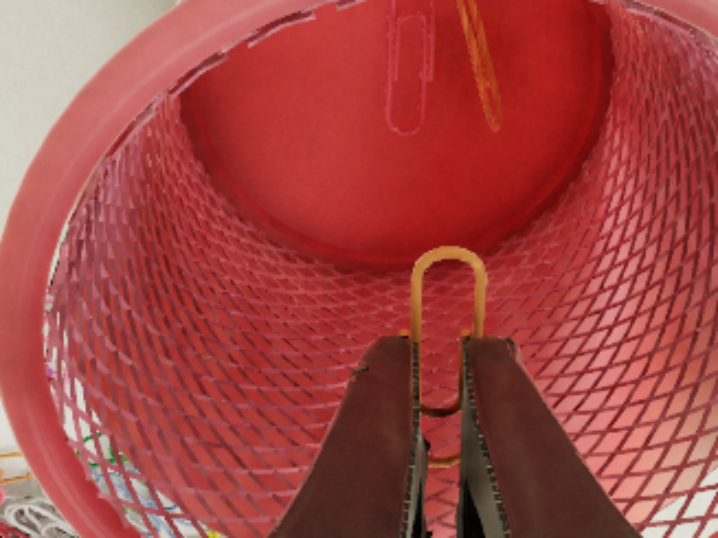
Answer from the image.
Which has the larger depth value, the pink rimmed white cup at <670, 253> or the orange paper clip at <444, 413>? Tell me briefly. The more distant is the pink rimmed white cup.
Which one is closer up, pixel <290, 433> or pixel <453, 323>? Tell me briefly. pixel <290, 433>
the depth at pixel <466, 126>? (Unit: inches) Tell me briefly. Looks like 7.2 in.
